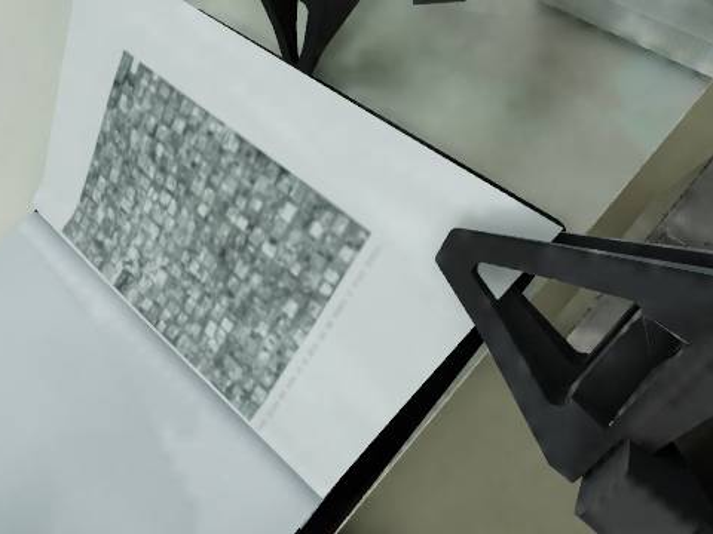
estimated depth of pixel (352,174) (centimeters): 17.0
pixel (627,407) camera depth (centimeters): 10.4
distance camera to pixel (660,367) (centimeters): 10.3
nearest to cam (pixel (410,230)|pixel (161,380)): pixel (410,230)
